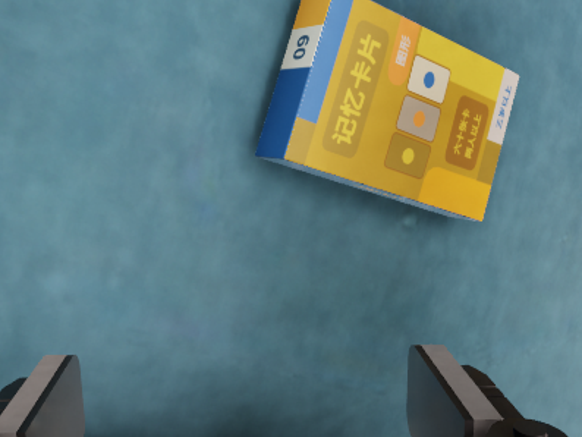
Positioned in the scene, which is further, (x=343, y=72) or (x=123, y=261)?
(x=343, y=72)

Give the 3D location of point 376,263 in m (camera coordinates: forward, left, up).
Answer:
(0.386, -0.049, -0.026)

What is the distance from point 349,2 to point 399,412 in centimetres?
24.9

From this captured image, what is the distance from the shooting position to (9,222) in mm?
259

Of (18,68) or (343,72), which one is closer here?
(18,68)

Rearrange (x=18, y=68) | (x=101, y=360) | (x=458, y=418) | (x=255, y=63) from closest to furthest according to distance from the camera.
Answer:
(x=458, y=418)
(x=18, y=68)
(x=101, y=360)
(x=255, y=63)

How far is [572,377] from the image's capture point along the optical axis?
1.748ft

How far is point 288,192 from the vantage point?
34.1 centimetres

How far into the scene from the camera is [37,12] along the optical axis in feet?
0.837

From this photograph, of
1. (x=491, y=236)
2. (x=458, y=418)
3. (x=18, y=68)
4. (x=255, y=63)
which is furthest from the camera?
(x=491, y=236)

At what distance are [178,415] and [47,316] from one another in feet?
0.285

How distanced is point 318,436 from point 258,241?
0.127 meters

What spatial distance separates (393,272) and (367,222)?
0.129 feet

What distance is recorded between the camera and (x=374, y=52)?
330 millimetres

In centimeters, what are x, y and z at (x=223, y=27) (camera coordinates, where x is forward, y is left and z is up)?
(30.6, 3.2, 8.9)

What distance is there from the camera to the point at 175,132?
0.298 meters

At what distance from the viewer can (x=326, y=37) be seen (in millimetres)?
311

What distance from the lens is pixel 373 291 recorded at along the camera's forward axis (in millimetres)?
388

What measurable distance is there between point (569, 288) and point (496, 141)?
0.579 ft

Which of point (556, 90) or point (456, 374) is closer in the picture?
point (456, 374)

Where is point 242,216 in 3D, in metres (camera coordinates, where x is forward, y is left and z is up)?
(0.326, 0.024, 0.001)

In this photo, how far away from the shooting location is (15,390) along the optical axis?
0.434ft

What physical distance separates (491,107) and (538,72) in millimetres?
86
